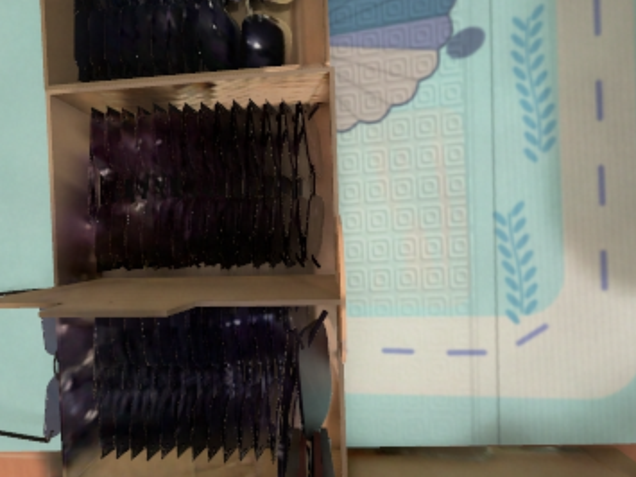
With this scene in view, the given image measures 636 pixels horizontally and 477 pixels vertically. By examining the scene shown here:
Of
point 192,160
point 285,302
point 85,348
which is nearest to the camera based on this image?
point 285,302

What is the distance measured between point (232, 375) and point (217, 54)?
0.26 metres

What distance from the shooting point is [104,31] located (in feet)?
0.71

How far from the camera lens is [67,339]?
21.6 centimetres

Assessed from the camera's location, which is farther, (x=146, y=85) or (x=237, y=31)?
(x=237, y=31)

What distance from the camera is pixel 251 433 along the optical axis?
21.9 centimetres

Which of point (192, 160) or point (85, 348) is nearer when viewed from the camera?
point (192, 160)

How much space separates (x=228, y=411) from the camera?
0.20 meters

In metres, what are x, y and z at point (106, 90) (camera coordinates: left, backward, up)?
(0.170, -0.213, 0.117)

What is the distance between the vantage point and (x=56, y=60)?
0.22 meters

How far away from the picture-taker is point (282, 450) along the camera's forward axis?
130 mm

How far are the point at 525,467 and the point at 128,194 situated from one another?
0.40 metres

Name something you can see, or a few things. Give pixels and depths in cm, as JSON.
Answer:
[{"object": "cardboard tray box", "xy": [54, 38], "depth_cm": 22.1}]

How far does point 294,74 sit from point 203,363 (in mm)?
236

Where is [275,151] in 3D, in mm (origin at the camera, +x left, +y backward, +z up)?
(35, -209, 66)

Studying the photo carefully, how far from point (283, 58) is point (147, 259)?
0.687 ft

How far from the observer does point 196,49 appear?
8.83 inches

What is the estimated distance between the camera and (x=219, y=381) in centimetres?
21.3
